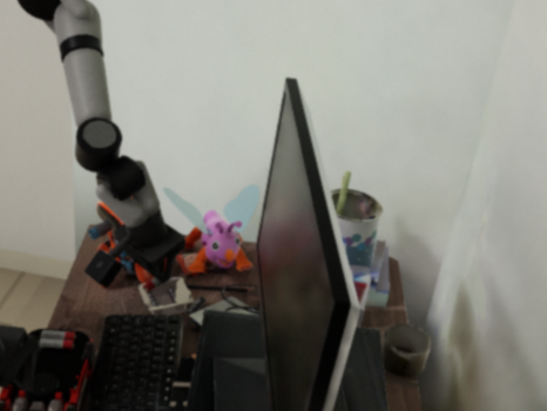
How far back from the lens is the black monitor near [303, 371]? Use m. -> I'd say 0.78m.
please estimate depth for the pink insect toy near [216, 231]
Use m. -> Somewhere near 1.43m.
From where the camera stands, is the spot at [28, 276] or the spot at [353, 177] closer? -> That's the spot at [353, 177].
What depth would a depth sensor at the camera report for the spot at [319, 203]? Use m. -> Roughly 0.80m.
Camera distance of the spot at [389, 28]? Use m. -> The camera is 1.40m from the spot at [389, 28].
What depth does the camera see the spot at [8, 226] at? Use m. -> Roughly 2.49m.
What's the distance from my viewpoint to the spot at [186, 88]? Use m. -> The camera is 1.85m from the spot at [186, 88].
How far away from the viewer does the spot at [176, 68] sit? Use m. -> Somewhere near 1.85m.
